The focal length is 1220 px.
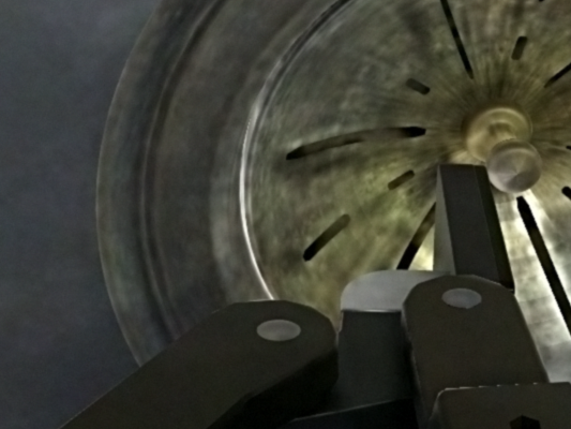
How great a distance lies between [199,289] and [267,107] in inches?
1.25

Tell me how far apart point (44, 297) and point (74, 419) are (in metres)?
0.09

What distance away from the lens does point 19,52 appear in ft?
0.57

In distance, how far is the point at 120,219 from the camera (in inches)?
7.37

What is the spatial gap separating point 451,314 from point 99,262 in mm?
82

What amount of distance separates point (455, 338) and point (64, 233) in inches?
3.39

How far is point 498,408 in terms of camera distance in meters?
0.10

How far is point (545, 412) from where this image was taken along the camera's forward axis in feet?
0.32

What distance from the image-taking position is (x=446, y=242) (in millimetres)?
148

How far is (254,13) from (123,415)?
0.08 meters

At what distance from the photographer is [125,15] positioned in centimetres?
17.0

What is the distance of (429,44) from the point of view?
0.20m

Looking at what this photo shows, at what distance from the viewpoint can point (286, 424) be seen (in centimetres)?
11.6

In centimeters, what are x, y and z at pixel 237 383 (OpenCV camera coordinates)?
(-0.4, 1.5, 11.0)

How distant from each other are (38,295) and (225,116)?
41mm

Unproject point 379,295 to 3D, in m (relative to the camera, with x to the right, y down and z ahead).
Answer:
(0.011, 0.009, 0.136)

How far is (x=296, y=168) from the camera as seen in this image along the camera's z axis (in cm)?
20.0

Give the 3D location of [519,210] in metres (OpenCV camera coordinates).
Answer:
(0.042, -0.001, 0.218)

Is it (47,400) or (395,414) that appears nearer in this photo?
(395,414)
